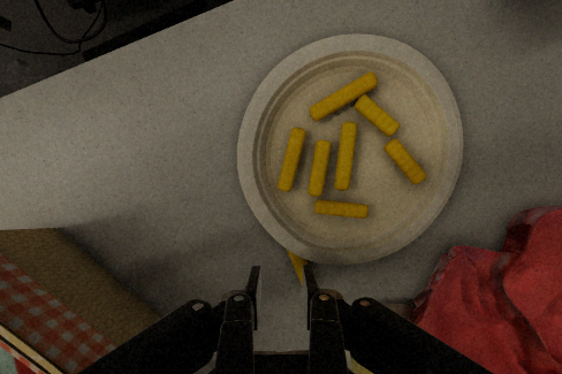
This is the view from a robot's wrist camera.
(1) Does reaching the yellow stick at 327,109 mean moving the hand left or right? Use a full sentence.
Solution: With the gripper as reference, the yellow stick at 327,109 sits to the right.
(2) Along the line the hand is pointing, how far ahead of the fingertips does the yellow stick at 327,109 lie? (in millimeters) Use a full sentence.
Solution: The axial distance from the jaws to the yellow stick at 327,109 is 44 millimeters.
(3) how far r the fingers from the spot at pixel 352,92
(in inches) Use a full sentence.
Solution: Distance from the claw tips to the spot at pixel 352,92 is estimated at 5.7 inches.
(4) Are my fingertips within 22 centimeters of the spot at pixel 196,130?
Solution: Yep
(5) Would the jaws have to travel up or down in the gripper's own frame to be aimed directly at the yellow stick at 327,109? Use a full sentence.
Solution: For pointing at the yellow stick at 327,109, the required vertical shift in the end effector's frame is up.
